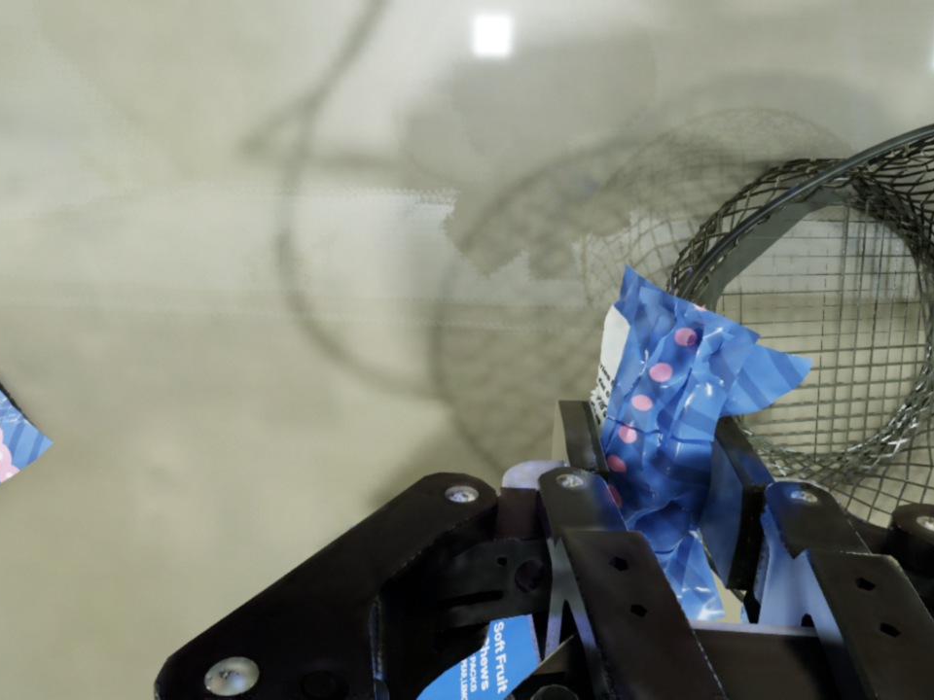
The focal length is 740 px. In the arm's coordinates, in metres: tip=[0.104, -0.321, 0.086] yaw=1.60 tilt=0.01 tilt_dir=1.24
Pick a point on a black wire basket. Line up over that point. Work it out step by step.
Black wire basket: at (804, 197)
Spot straight below the gripper: (574, 284)
Offset right in the image ~ 0.054 m
Offset up in the image ~ 0.052 m
Image right, in the arm's axes = (cos(yaw), sin(yaw)) = (cos(1.60), sin(1.60)) = (-0.029, 1.000)
Image up, in the arm's axes = (-sin(yaw), cos(yaw)) = (-1.000, -0.029)
Move = offset right * image right + offset up * image up = 0.054 * (-0.029, 1.000) + 0.052 * (-1.000, -0.029) = (-0.054, 0.052) m
Target = tip + move = (0.104, -0.321) + (-0.054, 0.052) = (0.050, -0.269) m
Length of the move = sqrt((-0.054)**2 + 0.052**2) = 0.075 m
Lined up to begin with (within 0.02 m)? 0.075 >= 0.02, so no
